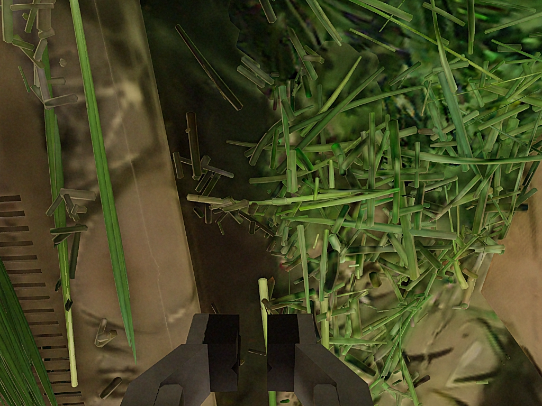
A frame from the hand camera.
the loose green chives seen at 437,114 camera distance	30.0 centimeters
the chive stalk seen at 98,148 or pixel 402,316 farther away	pixel 402,316
pixel 134,141 camera range	27.4 centimeters
pixel 274,191/pixel 66,11 farther from lens	pixel 274,191
pixel 359,217 distance to camera	31.6 centimeters
line length pixel 402,316 to the chive stalk seen at 98,148	26.2 centimeters
